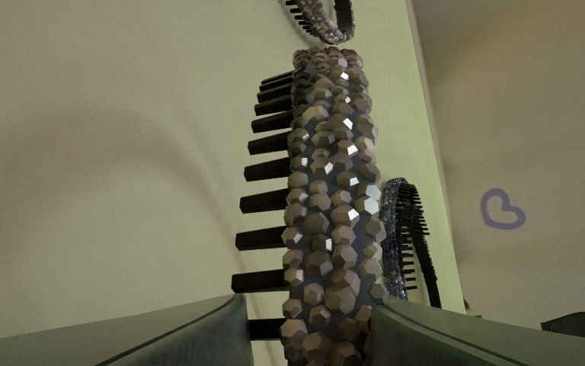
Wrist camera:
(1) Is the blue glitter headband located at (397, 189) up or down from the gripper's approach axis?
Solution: Move the gripper down.
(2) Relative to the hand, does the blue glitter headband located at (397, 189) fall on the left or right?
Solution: The answer is right.
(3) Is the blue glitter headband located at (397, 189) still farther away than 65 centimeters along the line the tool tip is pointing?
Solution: No.
